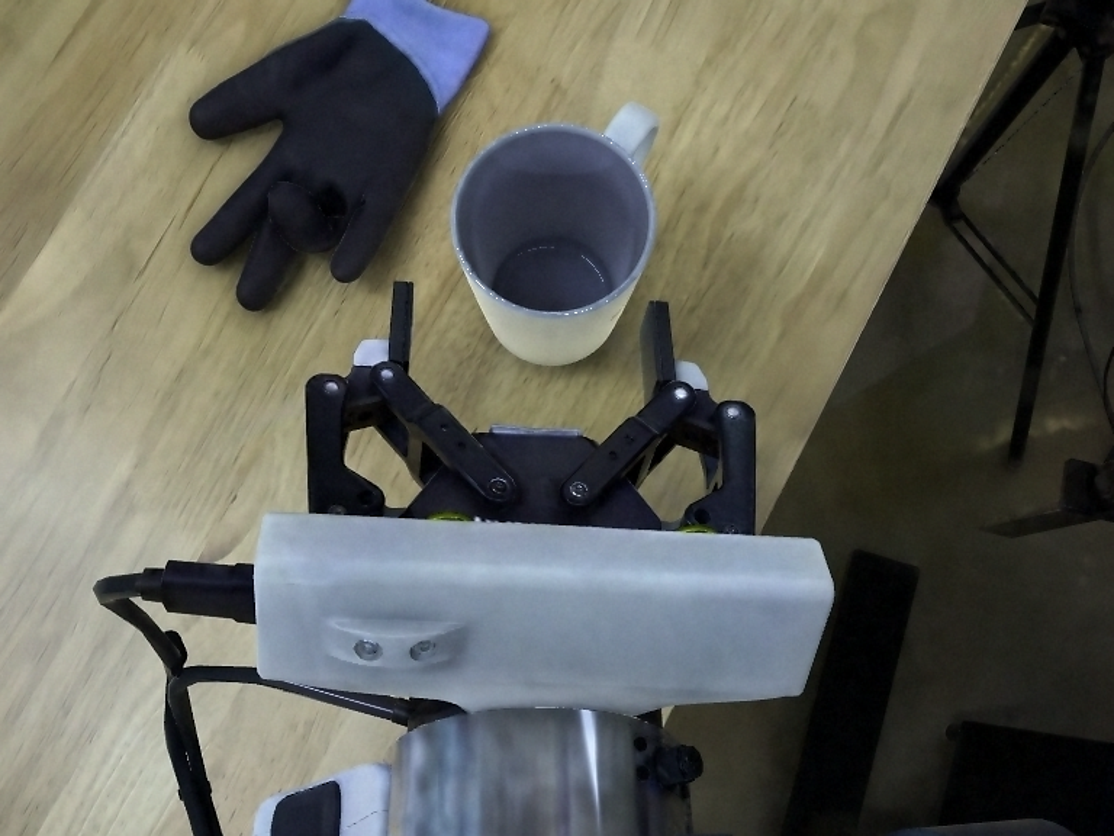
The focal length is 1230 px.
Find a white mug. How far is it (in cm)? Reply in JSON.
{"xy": [544, 211], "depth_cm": 59.3}
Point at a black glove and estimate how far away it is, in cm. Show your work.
Position in the image: (393, 70)
Edges: (215, 87), (410, 187)
Size in pixels = sqrt((410 - 215)^2 + (187 - 87)^2) = 219 px
Real size: about 11.5 cm
Depth = focal length * real size / size in pixels = 1230 * 11.5 / 219 = 64.6 cm
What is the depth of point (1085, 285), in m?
1.339
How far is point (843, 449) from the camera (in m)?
1.306
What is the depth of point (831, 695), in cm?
119.2
